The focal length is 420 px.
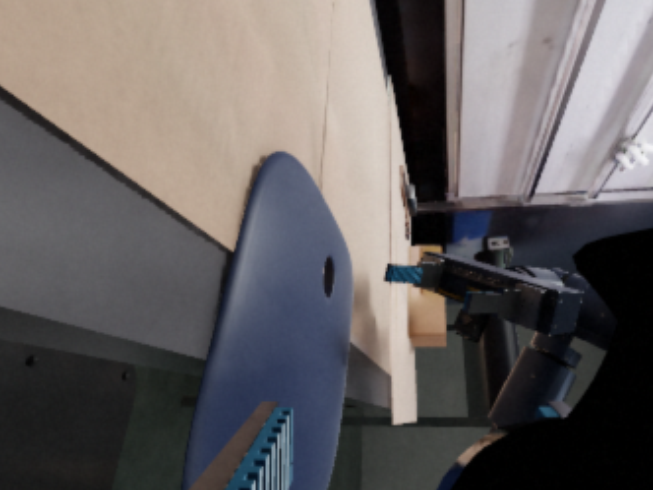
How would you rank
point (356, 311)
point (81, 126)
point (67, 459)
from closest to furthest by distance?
point (81, 126) → point (356, 311) → point (67, 459)

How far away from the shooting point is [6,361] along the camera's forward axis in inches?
17.98

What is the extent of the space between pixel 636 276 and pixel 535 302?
0.406 meters

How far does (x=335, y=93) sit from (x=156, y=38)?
0.279 metres

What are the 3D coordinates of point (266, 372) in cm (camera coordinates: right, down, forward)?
(-2.6, 6.1, 21.8)

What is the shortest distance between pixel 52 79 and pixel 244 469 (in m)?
0.102

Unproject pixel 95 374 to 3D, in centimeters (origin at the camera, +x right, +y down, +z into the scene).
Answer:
(-26.4, 14.8, 55.8)

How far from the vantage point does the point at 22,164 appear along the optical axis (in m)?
0.109

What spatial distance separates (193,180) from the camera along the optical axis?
0.171m

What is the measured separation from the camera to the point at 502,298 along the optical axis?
364 mm

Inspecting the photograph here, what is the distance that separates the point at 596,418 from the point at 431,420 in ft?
5.260

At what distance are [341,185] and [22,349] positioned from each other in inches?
13.83

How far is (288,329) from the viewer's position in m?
0.241

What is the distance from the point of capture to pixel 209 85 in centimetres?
18.3

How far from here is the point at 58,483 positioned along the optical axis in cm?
51.2

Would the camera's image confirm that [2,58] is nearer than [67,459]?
Yes

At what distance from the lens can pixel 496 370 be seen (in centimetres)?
111.8

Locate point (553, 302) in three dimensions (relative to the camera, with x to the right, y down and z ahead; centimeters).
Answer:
(21.2, 5.1, 37.0)

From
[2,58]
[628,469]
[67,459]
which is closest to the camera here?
[628,469]

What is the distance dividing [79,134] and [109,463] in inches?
22.63

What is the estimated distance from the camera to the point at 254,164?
0.740ft

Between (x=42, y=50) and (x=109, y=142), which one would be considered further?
(x=109, y=142)

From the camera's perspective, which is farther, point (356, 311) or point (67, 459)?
point (67, 459)
